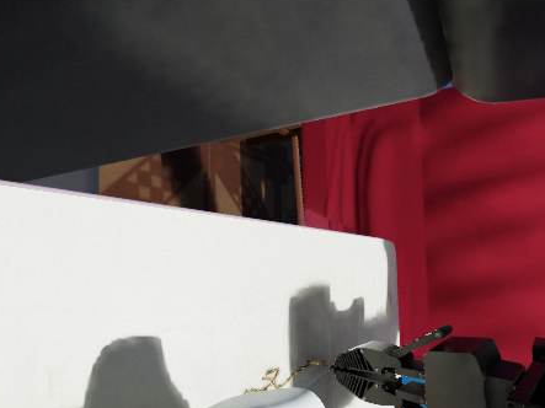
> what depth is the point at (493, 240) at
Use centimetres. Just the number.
83
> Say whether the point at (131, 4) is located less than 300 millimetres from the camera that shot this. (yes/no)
yes
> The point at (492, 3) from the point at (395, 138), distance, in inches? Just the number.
36
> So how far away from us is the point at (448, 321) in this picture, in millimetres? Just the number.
876
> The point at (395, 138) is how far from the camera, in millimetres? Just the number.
1014
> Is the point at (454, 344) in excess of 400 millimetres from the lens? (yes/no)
no
